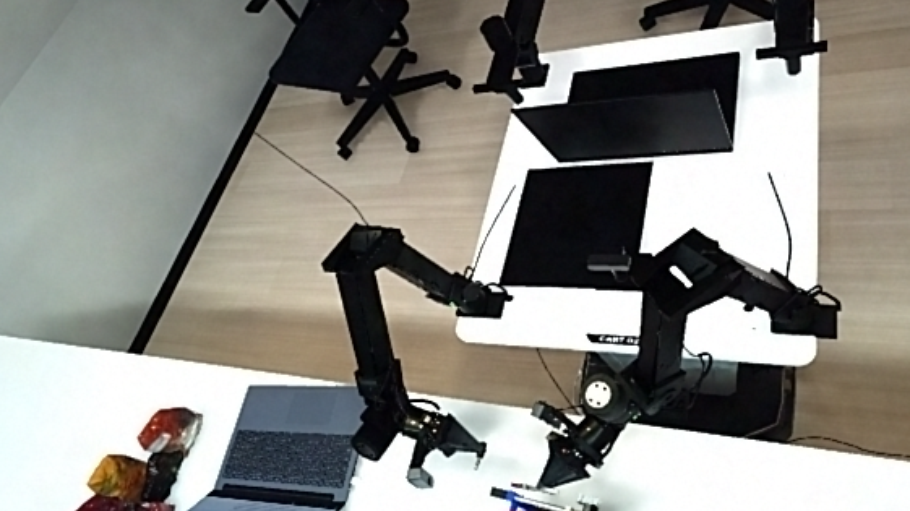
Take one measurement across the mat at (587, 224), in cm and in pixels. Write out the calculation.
Real size: about 28.8 cm
Endpoints: (514, 222), (643, 226)
Size in pixels = sqrt((643 - 514)^2 + (226 - 222)^2) = 129 px
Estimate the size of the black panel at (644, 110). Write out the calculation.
Real size: about 45.9 cm
Endpoints: (520, 123), (736, 101)
Size in pixels = sqrt((736 - 520)^2 + (123 - 101)^2) = 217 px
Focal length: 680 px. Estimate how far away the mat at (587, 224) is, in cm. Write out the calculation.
Distance from the camera = focal length * real size / size in pixels = 680 * 28.8 / 129 = 151.8 cm
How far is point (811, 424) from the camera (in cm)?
175.7
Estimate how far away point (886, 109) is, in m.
2.142
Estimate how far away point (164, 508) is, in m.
1.467
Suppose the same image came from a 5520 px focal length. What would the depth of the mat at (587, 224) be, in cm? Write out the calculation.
Distance from the camera = focal length * real size / size in pixels = 5520 * 28.8 / 129 = 1232.4 cm
